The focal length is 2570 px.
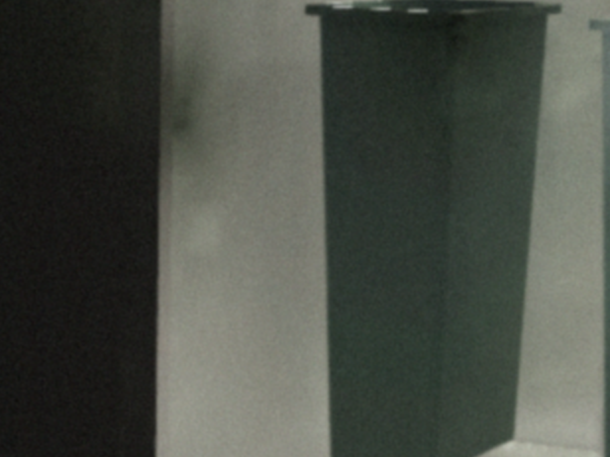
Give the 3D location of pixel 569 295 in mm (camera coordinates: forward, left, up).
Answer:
(3617, -373, -95)

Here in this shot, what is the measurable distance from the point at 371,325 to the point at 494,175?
265mm

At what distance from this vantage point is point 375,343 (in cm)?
332.6

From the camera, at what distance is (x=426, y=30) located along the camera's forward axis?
3.23 m

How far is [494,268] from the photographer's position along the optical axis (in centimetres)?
343.3

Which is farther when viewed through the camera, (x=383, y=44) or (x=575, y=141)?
(x=575, y=141)

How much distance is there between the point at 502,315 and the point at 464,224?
0.20 meters

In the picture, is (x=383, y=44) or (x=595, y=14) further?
(x=595, y=14)

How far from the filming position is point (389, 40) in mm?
3255

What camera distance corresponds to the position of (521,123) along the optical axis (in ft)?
11.35

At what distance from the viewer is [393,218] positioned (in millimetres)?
3288

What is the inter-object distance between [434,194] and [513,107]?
0.23 meters

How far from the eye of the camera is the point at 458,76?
10.676 feet

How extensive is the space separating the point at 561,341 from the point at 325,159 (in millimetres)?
516

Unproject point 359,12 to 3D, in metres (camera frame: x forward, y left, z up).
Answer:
(3.253, -0.069, 0.272)

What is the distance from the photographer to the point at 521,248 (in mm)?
3513

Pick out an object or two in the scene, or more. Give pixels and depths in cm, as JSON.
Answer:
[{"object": "waste bin", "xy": [440, 258], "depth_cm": 328.2}]
